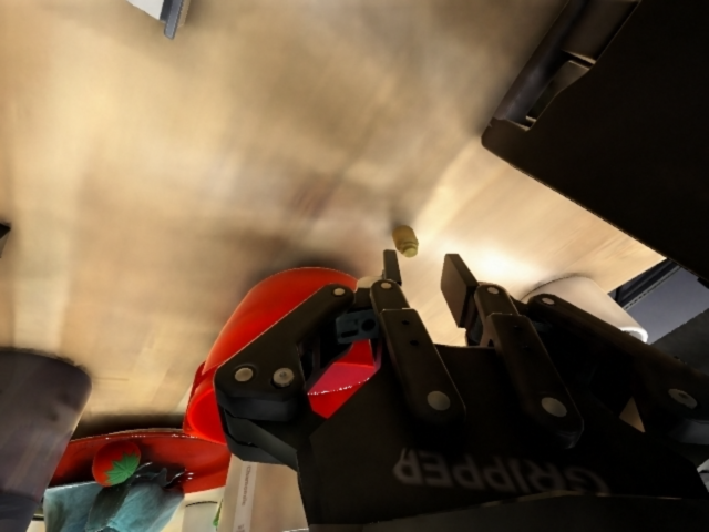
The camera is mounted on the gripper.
| the toy strawberry at (x=126, y=456) depth estimate | 0.334 metres. |
| pixel (x=485, y=252) observed depth | 0.224 metres. |
| deeper object, pixel (x=259, y=136) vs pixel (x=12, y=468) | Pixel (x=12, y=468). |
| depth at pixel (x=112, y=65) | 0.120 metres. |
| more distant: pixel (x=649, y=26) or pixel (x=454, y=244) | Pixel (x=454, y=244). |
| pixel (x=366, y=265) → the toy strawberry at (x=126, y=456) length | 0.352 metres. |
| pixel (x=366, y=265) distance from lens | 0.216 metres. |
| distance between pixel (x=259, y=136) and pixel (x=649, y=26) | 0.146 metres. |
